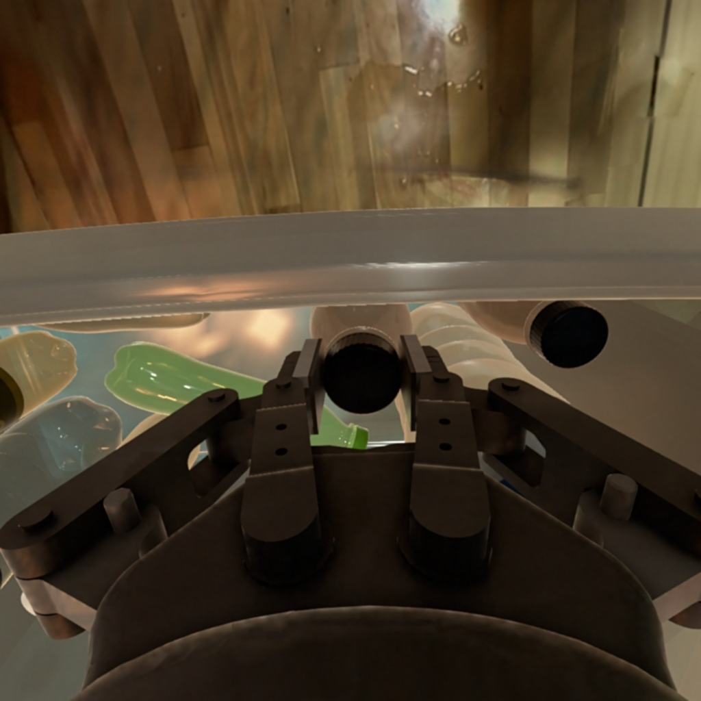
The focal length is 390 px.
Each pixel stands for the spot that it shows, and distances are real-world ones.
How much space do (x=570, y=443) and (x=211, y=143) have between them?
16.78 inches

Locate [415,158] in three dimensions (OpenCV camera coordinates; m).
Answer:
(0.067, -0.196, 0.397)

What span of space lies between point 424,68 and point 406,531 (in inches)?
16.82

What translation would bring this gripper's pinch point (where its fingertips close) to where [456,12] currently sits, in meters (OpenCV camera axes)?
(0.091, -0.310, 0.196)

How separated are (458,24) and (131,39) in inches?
11.79

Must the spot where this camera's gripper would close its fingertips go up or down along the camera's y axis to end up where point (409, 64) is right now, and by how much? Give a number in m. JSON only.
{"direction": "up", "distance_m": 0.275}

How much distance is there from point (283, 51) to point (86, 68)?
187mm

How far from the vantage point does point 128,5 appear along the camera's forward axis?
349 mm

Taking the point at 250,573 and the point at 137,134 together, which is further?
the point at 137,134

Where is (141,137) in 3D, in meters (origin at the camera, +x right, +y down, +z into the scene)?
(-0.209, -0.213, 0.390)

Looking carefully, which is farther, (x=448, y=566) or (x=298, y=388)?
(x=298, y=388)

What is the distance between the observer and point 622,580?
0.057 m

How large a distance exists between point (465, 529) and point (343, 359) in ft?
0.304

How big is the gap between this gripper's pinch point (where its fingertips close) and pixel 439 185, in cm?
32.1

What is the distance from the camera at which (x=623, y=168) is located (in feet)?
1.315

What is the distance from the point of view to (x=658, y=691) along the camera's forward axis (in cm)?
2.8

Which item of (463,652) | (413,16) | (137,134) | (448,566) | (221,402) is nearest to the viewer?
(463,652)

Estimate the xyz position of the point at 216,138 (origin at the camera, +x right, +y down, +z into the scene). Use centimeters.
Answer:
(-13.4, -21.2, 39.1)

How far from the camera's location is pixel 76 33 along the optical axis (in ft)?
1.172

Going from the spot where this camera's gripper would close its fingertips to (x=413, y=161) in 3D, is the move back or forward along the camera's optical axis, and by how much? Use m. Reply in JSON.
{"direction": "forward", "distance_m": 0.244}

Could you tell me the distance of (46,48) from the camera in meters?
0.362

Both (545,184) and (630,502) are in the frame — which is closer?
(630,502)

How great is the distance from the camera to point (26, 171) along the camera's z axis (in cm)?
40.3

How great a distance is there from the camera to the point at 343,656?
0.025 metres

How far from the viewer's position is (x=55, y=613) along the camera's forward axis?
0.072 meters

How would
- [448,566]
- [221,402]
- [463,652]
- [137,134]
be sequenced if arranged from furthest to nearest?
[137,134]
[221,402]
[448,566]
[463,652]

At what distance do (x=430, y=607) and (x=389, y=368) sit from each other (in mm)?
95
